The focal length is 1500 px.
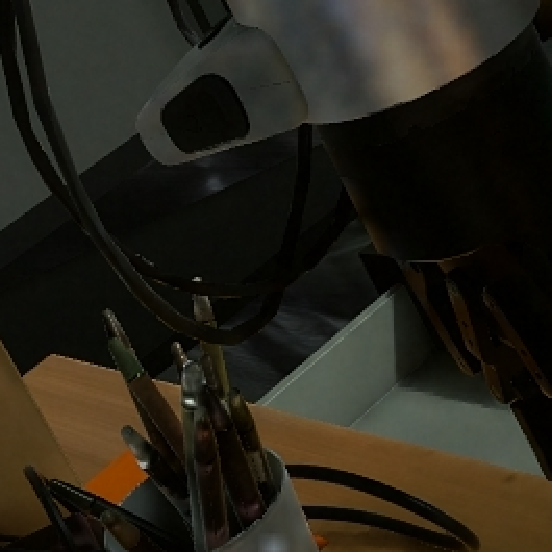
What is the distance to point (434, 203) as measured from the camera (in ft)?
1.485

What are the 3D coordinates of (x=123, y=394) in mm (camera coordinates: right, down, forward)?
(-93, 72, 909)

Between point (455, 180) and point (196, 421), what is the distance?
12.8cm

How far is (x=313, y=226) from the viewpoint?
1588 millimetres

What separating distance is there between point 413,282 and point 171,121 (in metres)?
0.129

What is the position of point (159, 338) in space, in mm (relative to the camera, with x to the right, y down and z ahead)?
(-118, 63, 1510)

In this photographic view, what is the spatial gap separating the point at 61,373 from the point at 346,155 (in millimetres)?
560

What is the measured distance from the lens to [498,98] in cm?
44.2

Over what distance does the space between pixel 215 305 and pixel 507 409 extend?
574 millimetres

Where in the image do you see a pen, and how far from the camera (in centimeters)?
[246,490], 53.7 centimeters

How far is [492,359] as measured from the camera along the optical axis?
52.6 centimetres

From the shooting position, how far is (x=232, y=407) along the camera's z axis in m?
0.523

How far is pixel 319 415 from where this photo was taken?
3.454ft

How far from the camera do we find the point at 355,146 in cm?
45.3

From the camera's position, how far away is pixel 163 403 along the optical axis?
592 mm
